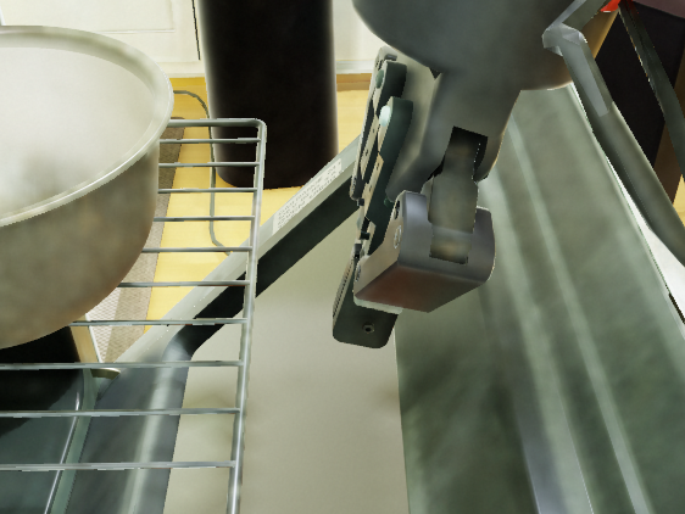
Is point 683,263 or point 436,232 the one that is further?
point 436,232

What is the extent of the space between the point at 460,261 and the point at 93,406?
0.549m

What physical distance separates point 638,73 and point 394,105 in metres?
0.426

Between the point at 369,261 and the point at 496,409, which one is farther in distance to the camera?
the point at 496,409

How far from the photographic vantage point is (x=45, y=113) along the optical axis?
1.402ft

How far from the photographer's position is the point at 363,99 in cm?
185.9

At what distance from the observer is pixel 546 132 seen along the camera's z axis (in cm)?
41.6

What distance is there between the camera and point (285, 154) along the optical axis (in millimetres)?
1531

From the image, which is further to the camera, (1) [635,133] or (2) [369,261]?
(1) [635,133]

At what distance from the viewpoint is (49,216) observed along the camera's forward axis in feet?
0.983

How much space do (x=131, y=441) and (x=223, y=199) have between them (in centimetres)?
102.9

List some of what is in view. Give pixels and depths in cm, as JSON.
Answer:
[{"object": "metal bowl", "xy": [23, 244], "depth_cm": 29.9}]

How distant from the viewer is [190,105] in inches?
72.35

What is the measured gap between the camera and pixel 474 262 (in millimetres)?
229

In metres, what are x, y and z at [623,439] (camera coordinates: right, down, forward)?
(0.093, 0.060, 0.277)

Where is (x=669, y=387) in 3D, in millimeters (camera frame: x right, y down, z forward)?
(107, 43, 275)

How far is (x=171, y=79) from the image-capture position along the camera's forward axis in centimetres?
193.6

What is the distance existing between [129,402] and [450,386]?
33.0 cm
